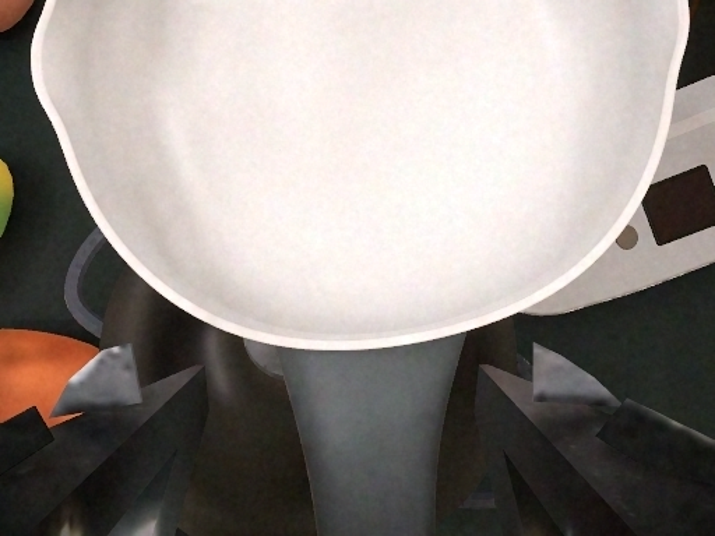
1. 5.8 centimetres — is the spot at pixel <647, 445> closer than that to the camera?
nope
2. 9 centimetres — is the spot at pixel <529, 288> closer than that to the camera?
nope
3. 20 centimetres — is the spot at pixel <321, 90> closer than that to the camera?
yep
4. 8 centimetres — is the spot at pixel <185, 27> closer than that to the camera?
nope
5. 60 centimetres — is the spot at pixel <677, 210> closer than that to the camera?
yep
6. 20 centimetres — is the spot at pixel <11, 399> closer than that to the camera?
nope
